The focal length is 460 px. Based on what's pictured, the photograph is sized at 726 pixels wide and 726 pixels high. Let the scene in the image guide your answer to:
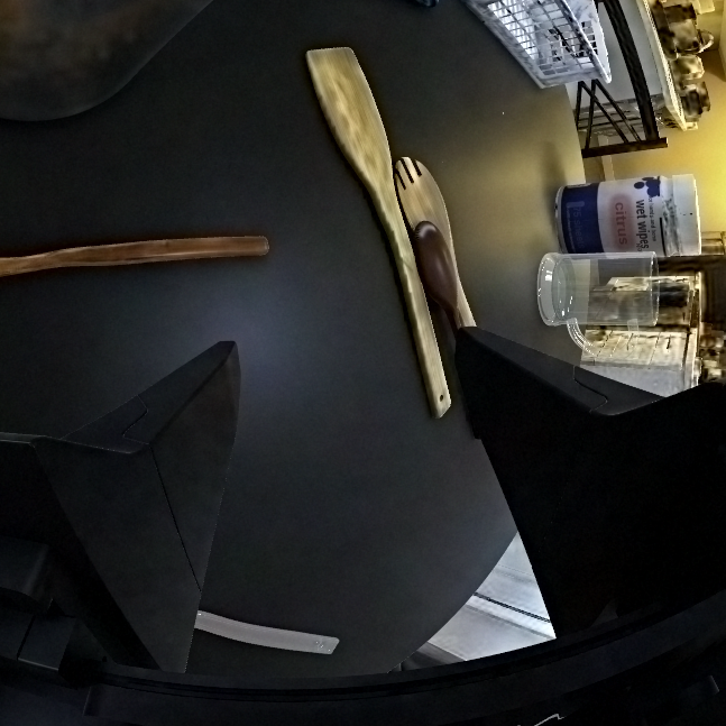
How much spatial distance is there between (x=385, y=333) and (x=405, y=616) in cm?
29.0

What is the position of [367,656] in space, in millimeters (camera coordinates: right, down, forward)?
(15, 282, 386)

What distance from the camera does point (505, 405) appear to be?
3.50 inches

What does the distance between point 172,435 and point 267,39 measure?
0.272 metres

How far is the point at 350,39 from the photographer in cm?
28.5

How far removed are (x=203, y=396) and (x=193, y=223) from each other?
0.560ft

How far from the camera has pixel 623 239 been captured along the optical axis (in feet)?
1.774

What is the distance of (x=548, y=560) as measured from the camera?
7.7 cm

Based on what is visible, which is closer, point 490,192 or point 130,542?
point 130,542

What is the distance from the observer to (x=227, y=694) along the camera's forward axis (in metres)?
0.039

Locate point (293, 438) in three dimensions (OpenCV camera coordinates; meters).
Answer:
(-0.042, 0.047, 0.286)

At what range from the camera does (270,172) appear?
0.819 ft

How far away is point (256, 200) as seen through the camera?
24.5 cm

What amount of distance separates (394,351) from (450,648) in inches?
62.94

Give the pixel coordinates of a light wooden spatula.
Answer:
[355, 116]

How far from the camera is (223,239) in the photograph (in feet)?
0.740

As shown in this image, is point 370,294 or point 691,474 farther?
point 370,294

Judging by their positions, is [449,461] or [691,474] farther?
[449,461]
